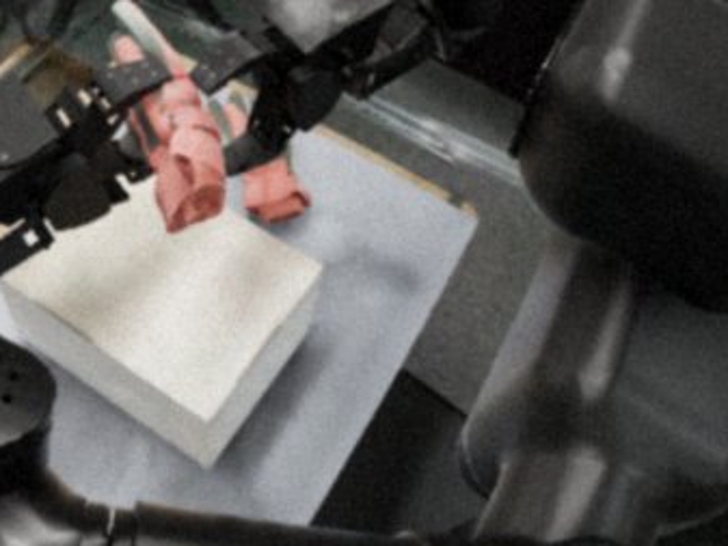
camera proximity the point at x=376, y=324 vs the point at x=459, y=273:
the point at x=376, y=324
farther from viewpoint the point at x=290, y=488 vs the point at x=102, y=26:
the point at x=102, y=26
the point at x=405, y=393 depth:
129.3 centimetres
